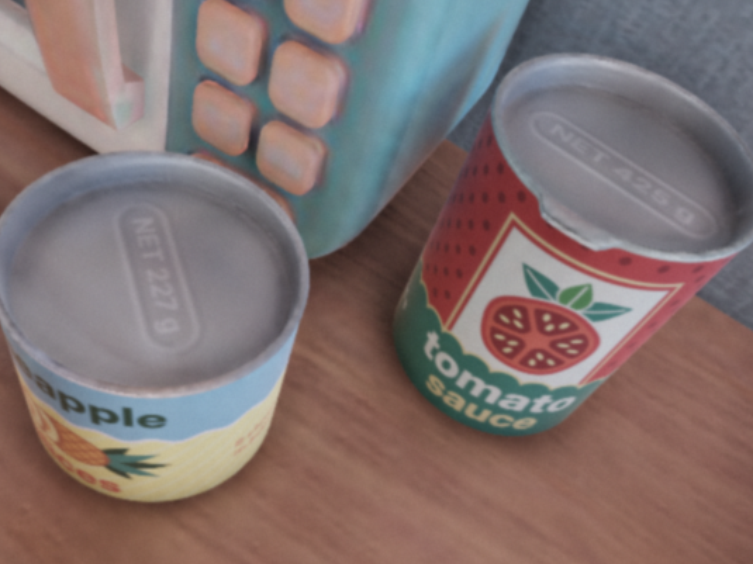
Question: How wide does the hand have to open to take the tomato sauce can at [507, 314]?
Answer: 0.061 meters

